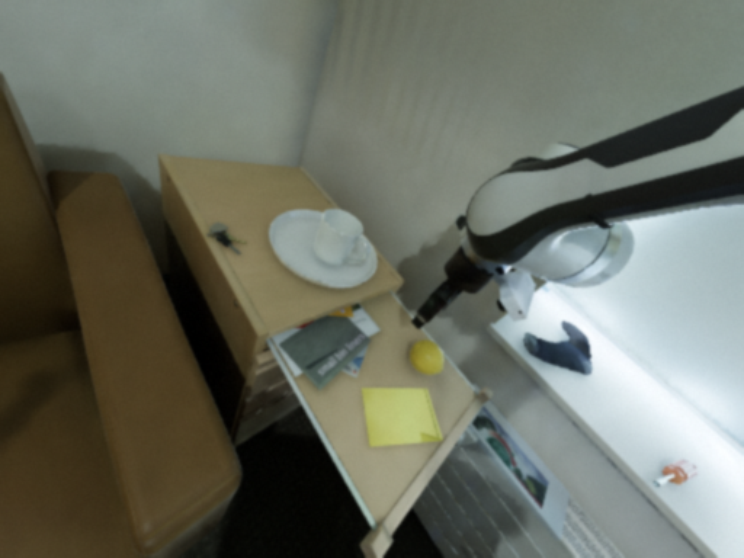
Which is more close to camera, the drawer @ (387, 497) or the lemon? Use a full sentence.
The drawer @ (387, 497) and the lemon differ in depth, and the closer of them is the drawer.
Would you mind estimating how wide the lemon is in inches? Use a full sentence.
The lemon is roughly 2.7 in across.
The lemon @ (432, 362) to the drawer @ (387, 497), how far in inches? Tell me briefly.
Straight-line distance, the lemon @ (432, 362) to the drawer @ (387, 497): 8.9 in.
